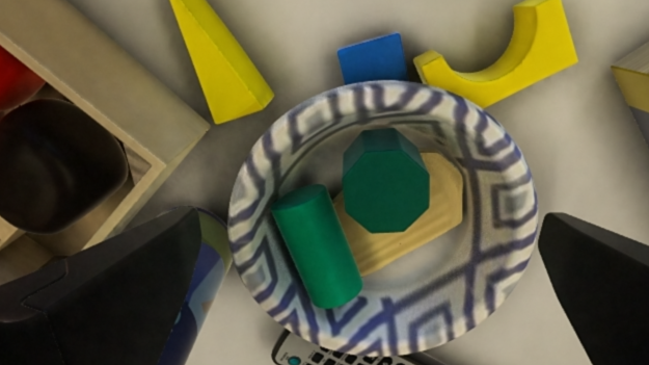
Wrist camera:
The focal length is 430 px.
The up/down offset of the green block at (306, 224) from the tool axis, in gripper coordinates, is 1.9 in down.
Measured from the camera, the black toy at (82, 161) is 7.5 in away.
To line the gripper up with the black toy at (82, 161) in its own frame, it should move 4.8 in left and 0.5 in down.
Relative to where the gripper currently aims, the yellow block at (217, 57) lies 2.4 in left and 1.1 in up.
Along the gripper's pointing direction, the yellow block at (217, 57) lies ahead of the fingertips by 3.9 in.
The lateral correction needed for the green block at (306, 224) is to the left.
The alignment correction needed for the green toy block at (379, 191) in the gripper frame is 0.4 in right and 1.0 in down.
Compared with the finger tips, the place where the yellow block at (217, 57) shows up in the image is higher.
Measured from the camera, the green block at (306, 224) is 8.3 in away.
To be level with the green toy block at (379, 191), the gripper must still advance 2.9 in.
